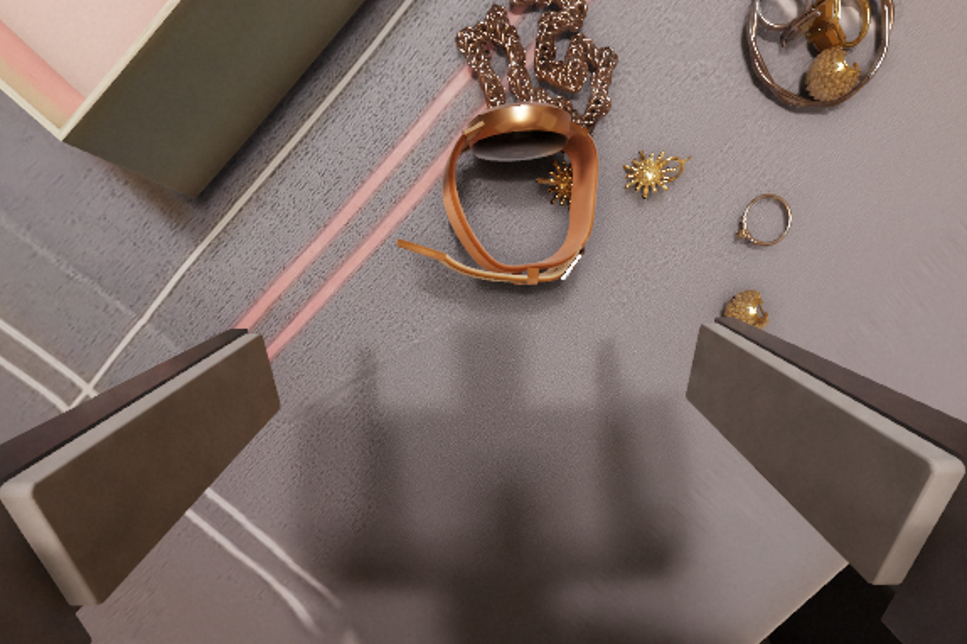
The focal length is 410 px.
Question: Is the point at [544, 34] within 4.5 cm of the gripper's line of approach?
Answer: No.

Question: closest to fingertips? the gold ring at [831, 17] / the watch at [506, 123]
Reply in plain English.
Answer: Of the gold ring at [831, 17] and the watch at [506, 123], the one closer to the gripper's fingertips is the watch.

Question: If you want to line up with the spiky gold jewelry at [651, 174], is it a left or a right move? Reply in plain English.
Answer: Relative to my fingers, the spiky gold jewelry at [651, 174] is on my right.

